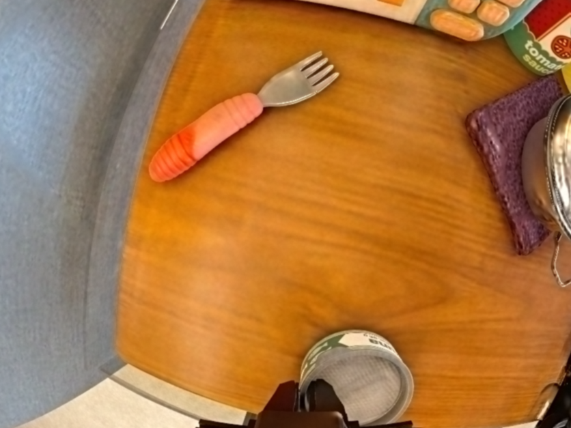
Looking through the camera, the fork at (193, 139) is about 15.3cm away.
From the viewpoint of this photo, point (246, 216) is 16.9cm away.
distance from the fork at (193, 139) to point (466, 407) is roughly 27.4cm
The vector from point (280, 125) to point (246, 216) has a length of 5.9cm.
Seen from the camera, point (280, 125) lies at a depth of 16.6cm.
Point (466, 407) sits 15.5cm from the camera.
The scene depth at point (498, 91) is 15.1cm.
The distance between the lens and point (239, 43) is 16.9cm.
